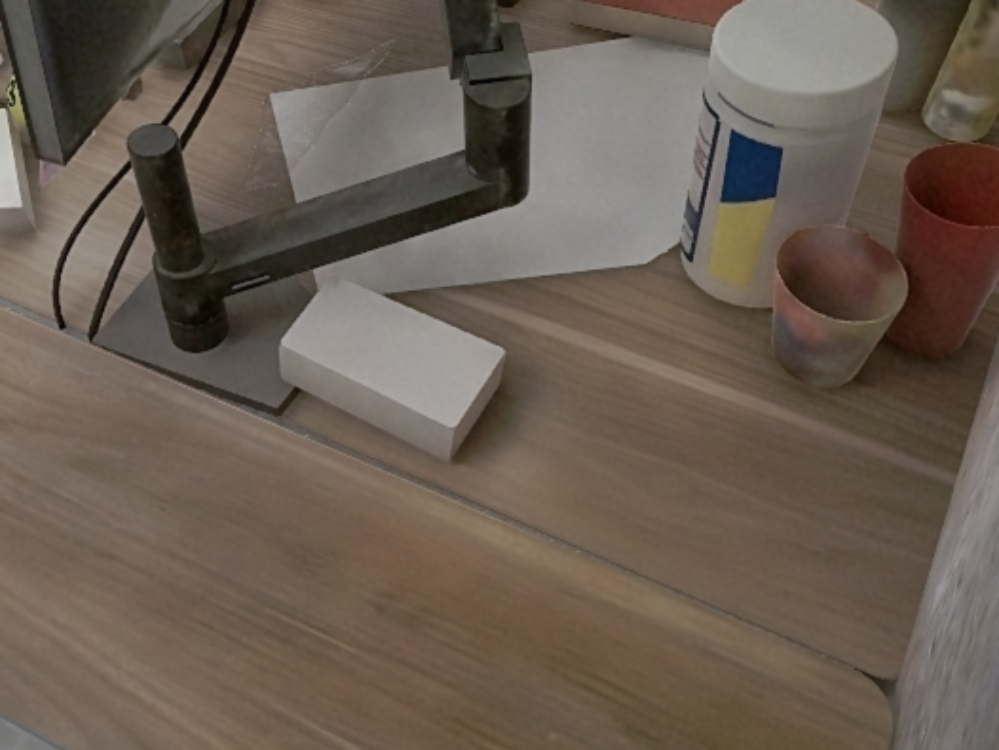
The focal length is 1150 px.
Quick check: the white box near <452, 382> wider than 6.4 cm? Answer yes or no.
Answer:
Yes.
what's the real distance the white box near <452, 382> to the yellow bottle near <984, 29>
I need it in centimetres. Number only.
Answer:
51.4
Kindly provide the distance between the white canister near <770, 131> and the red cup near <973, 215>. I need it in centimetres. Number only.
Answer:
18.5
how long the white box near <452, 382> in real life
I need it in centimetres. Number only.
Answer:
14.9
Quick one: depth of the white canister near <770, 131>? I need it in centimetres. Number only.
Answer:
75.1
